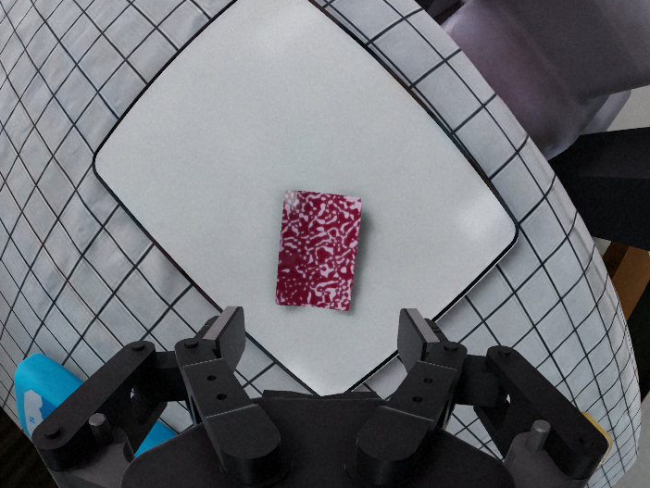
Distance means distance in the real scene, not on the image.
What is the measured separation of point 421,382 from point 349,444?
2.5 centimetres

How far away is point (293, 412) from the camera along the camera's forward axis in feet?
0.243

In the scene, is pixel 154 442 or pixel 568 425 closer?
pixel 568 425

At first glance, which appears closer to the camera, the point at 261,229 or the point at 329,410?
the point at 329,410

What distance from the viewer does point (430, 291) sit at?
0.252 metres

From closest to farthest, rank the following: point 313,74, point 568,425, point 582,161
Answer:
point 568,425 < point 313,74 < point 582,161

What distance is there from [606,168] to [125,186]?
0.609 metres

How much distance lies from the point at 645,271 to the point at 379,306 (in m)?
0.815

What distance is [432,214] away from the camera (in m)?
0.241

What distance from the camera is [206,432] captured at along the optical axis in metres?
0.064

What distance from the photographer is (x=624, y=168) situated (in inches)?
13.01

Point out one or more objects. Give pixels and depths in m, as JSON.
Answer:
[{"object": "whiteboard", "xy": [270, 81], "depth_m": 0.223}]

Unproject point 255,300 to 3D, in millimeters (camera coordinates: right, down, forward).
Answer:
(-54, 44, 252)

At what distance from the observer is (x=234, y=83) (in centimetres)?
22.3

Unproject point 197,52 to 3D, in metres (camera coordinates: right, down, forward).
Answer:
(-0.099, -0.150, 0.217)

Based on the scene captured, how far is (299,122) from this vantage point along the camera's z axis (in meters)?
0.229

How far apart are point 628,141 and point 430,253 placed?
0.452 meters

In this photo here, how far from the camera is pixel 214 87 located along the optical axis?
0.223 m
